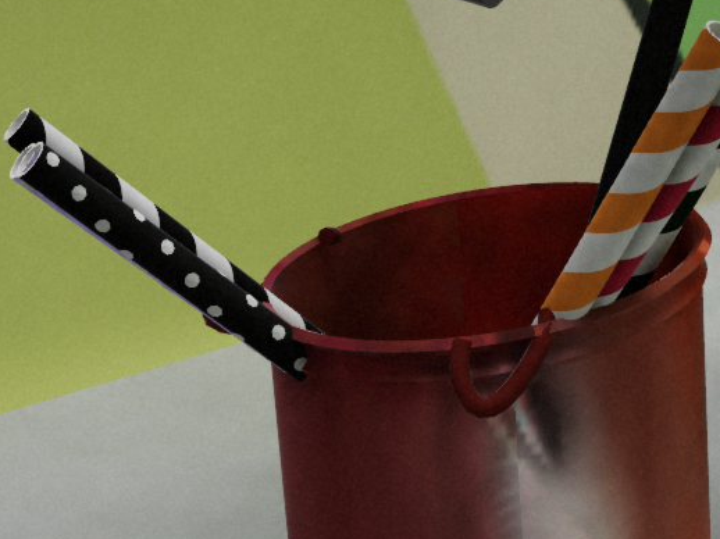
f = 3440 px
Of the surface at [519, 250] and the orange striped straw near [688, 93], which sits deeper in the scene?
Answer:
surface at [519, 250]
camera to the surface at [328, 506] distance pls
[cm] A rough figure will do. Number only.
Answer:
75
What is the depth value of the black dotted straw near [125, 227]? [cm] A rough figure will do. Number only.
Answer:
73
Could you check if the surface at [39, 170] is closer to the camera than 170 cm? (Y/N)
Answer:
Y
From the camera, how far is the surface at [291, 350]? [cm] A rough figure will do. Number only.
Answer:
74
